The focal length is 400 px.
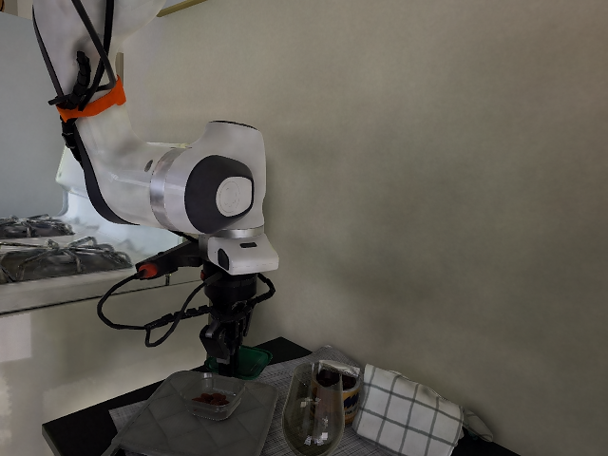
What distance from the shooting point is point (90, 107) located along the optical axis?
0.401m

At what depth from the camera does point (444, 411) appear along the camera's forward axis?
60.5 cm

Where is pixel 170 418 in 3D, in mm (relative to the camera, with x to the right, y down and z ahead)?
(-207, 295, 620)

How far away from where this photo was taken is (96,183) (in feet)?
1.462

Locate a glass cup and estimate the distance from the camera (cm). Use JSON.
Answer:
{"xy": [311, 394], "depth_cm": 53.6}

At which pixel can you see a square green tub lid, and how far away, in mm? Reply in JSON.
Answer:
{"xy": [247, 370], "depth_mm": 607}

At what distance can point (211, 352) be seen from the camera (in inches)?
21.54

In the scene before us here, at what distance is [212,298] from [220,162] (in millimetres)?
201

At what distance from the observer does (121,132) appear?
1.468 ft

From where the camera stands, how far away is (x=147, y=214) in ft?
1.427

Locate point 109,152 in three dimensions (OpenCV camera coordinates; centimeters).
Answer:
(-21.4, -8.3, 44.0)

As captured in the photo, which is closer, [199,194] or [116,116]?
[199,194]

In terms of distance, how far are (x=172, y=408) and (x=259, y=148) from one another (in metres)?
0.442

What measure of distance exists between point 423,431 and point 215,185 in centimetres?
47.3

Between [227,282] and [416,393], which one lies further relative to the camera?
[416,393]

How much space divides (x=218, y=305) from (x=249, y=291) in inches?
1.82

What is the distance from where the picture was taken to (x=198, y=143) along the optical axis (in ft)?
1.486

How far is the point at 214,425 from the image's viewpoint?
0.612 m

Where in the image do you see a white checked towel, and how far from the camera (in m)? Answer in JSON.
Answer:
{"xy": [428, 427], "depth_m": 0.592}

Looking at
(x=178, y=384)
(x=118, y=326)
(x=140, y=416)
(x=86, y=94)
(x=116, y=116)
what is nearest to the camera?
(x=86, y=94)
